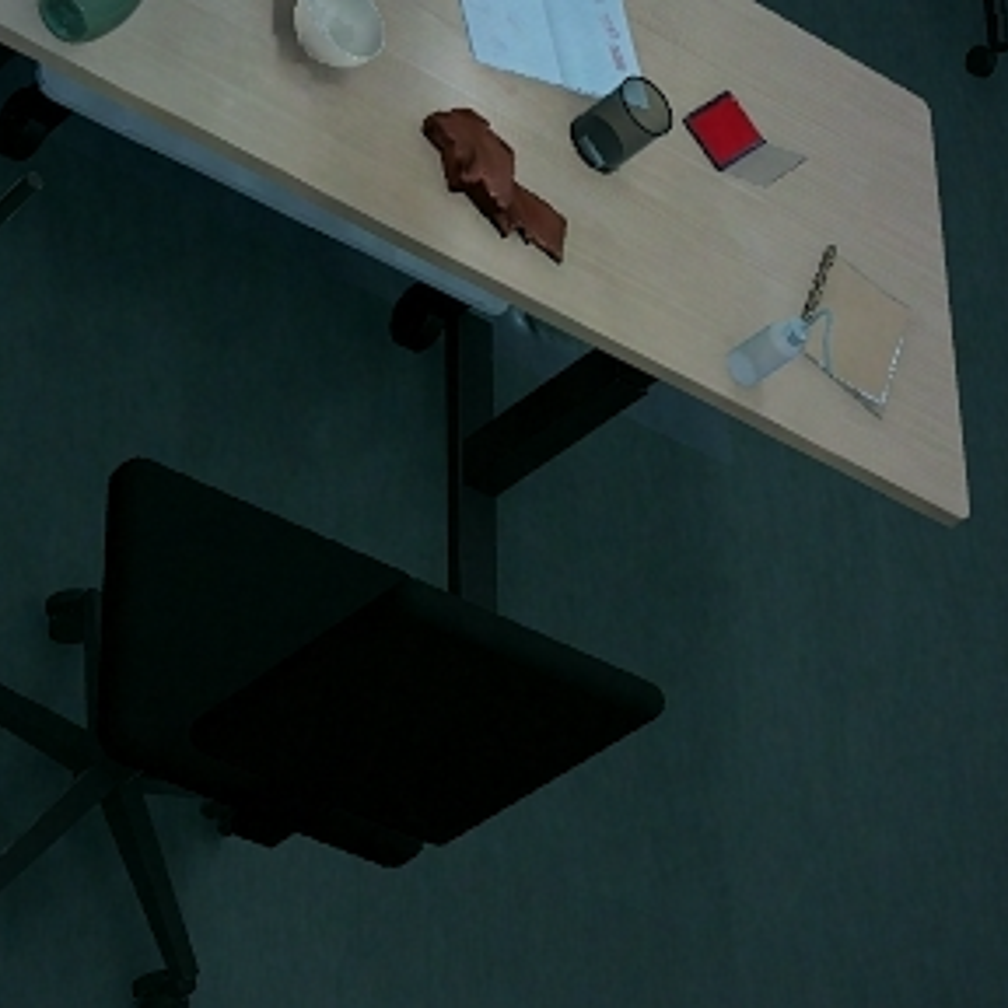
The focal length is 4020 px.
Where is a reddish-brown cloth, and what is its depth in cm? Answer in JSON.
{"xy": [491, 169], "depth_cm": 483.0}
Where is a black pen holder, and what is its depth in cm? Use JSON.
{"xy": [607, 134], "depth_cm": 499.0}
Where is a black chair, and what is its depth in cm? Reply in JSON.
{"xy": [253, 719], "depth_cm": 435.1}
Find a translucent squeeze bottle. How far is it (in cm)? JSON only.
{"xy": [768, 348], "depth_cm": 496.9}
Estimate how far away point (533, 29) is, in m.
5.08
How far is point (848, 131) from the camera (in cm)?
543.6
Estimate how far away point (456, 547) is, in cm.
566.9
